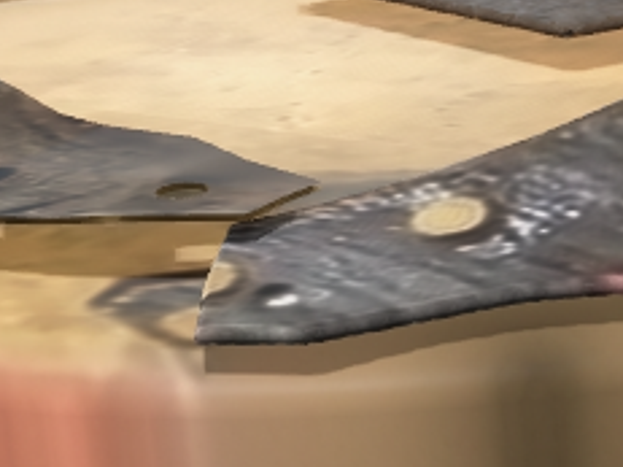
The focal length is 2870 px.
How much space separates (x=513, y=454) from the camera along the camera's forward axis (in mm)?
247

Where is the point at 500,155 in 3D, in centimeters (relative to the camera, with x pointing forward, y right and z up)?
(27.3, 1.8, 0.7)

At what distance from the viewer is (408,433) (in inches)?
9.66

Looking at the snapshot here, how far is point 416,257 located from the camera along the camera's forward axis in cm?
25.6

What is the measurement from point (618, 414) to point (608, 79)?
0.296 feet

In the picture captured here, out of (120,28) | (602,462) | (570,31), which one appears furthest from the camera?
(120,28)

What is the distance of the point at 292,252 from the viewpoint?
0.855ft

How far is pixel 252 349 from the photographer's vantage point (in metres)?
0.25

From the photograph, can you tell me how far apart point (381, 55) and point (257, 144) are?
41mm

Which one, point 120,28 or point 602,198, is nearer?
point 602,198

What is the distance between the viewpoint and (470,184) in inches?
10.58

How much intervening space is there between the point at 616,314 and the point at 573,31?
8.6 centimetres

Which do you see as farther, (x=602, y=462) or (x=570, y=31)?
(x=570, y=31)

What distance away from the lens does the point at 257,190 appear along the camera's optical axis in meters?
0.27

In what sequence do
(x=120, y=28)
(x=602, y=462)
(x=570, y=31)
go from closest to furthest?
1. (x=602, y=462)
2. (x=570, y=31)
3. (x=120, y=28)

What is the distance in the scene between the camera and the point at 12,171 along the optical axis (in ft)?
0.94

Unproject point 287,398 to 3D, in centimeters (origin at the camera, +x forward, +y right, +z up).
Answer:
(24.6, -0.2, -1.4)

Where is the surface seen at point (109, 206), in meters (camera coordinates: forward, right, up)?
(0.269, -0.019, 0.003)

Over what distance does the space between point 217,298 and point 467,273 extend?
0.02 metres

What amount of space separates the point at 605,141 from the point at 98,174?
0.163 feet

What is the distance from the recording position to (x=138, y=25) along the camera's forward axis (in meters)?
0.37
